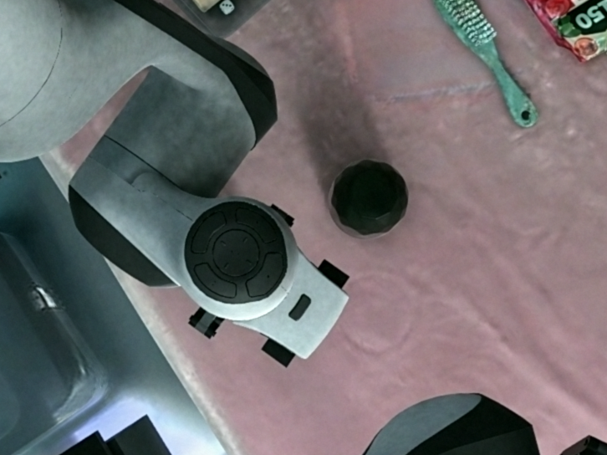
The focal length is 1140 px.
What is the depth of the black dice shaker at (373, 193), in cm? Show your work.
Real span ≈ 8.2 cm
Edges: (339, 228), (397, 170)
Span in the image = √((397 − 339)² + (228 − 170)²) = 82 px
Depth = focal length × real span ÷ span in the image = 1140 × 8.2 ÷ 82 = 114.0 cm
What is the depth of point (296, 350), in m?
0.89
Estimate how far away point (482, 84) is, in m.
1.14
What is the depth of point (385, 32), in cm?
115.4
